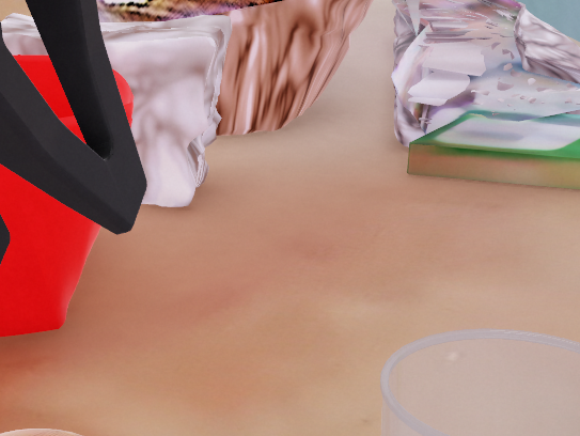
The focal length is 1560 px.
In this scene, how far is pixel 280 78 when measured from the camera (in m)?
0.913

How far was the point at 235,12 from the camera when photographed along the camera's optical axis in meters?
0.880

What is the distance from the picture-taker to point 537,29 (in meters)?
1.094

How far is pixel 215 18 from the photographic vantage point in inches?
31.60

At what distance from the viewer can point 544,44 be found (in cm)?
105.1

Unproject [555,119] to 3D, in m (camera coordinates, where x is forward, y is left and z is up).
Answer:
(0.923, -0.156, 0.058)

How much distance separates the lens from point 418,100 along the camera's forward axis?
0.912 meters

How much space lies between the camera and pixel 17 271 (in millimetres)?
631

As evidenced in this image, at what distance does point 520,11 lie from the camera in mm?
1186

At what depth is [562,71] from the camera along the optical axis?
102.1 centimetres

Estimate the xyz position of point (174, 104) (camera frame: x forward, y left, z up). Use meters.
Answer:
(0.779, 0.058, 0.057)

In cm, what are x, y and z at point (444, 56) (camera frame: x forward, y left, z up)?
(98.8, -9.7, 10.2)

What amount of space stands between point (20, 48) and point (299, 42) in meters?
0.190
